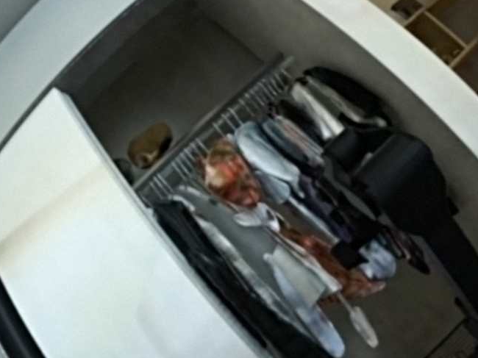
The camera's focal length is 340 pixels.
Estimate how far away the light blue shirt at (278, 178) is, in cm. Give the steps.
Actual size ≈ 11.2 cm
Edges: (263, 191), (295, 166)
Apparent size = √((295 − 263)² + (191 − 166)²) = 41 px
Depth = focal length × actual size / apparent size = 340 × 11.2 / 41 = 92.9 cm
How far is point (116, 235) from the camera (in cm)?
82.8
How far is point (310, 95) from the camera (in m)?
1.044
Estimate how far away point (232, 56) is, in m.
1.643
